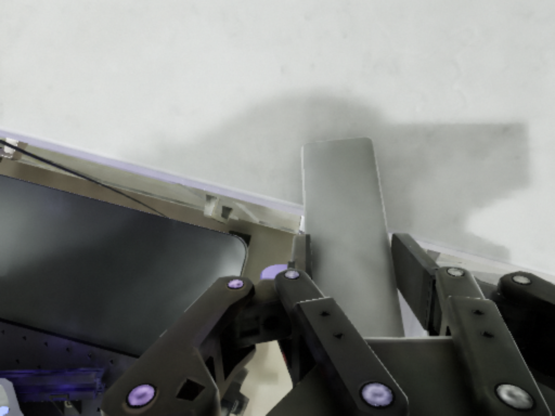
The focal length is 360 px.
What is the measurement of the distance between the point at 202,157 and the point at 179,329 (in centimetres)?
15.1

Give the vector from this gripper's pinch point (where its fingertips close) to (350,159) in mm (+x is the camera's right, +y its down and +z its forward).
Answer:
(4, -45, 19)

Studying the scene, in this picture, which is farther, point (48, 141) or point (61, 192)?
point (61, 192)

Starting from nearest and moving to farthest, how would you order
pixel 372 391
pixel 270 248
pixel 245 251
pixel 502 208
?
pixel 372 391, pixel 502 208, pixel 245 251, pixel 270 248

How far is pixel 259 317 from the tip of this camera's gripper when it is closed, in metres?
0.067

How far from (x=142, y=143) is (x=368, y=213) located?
5.91 inches

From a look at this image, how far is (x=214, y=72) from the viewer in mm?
238

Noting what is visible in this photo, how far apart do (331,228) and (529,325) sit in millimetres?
85

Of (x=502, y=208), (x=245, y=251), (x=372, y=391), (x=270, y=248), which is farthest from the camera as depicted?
(x=270, y=248)

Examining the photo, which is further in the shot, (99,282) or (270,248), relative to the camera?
(270,248)

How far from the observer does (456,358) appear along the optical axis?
89 millimetres

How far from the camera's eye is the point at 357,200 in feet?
0.583

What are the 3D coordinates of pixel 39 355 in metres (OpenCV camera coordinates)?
(-0.260, 0.162, 0.395)

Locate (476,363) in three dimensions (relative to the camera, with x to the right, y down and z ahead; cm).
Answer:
(4.3, 3.3, 7.7)

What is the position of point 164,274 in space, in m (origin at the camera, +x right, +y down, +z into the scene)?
(-0.128, 0.075, 0.409)

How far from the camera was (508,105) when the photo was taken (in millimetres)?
230

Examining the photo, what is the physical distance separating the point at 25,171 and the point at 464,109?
1.374 meters

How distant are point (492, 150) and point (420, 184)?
51 millimetres

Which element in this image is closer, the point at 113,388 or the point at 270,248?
the point at 113,388

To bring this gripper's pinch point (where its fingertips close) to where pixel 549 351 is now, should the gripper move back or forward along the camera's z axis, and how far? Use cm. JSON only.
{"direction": "back", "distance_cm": 5.6}

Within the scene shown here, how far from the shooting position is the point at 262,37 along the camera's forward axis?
0.240m

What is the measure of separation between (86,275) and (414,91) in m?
0.387

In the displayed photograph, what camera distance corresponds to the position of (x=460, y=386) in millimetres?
80

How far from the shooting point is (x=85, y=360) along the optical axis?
39.3cm

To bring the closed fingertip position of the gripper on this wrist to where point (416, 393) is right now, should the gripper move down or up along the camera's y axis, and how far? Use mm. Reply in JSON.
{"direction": "down", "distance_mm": 20}

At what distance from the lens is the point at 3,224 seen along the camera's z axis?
42.2cm

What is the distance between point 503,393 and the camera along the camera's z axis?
69 mm
